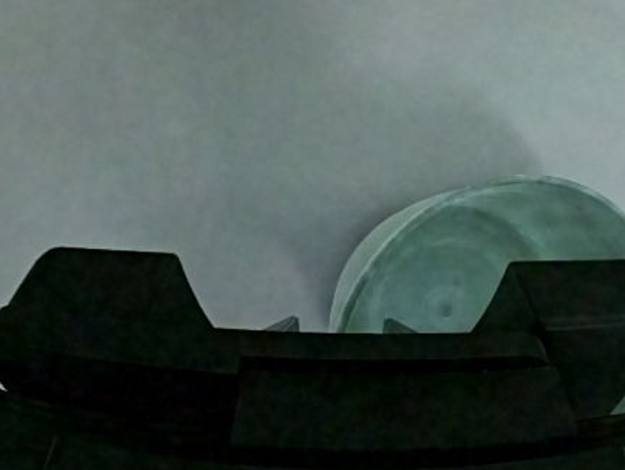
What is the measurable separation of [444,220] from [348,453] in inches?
7.63

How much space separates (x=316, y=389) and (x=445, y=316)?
19.4cm

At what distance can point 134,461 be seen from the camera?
0.03m

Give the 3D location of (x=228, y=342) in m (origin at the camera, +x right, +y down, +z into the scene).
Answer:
(-0.008, 0.010, 0.041)

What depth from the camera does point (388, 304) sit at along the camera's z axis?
0.717ft

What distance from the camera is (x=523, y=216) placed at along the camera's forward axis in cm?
19.1

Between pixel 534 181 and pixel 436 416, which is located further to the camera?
pixel 534 181

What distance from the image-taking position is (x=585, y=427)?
38 millimetres

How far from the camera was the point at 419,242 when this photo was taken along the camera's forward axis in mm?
217

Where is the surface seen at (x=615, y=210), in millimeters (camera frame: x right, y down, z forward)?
(101, -7, 133)

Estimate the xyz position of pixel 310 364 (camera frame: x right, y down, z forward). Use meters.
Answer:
(0.000, 0.011, 0.040)

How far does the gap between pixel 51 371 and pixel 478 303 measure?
0.21 metres

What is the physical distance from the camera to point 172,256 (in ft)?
0.17

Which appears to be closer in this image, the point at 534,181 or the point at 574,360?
the point at 574,360

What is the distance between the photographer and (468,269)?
0.22 meters

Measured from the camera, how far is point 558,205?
156 mm

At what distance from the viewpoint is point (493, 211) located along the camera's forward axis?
0.20 metres
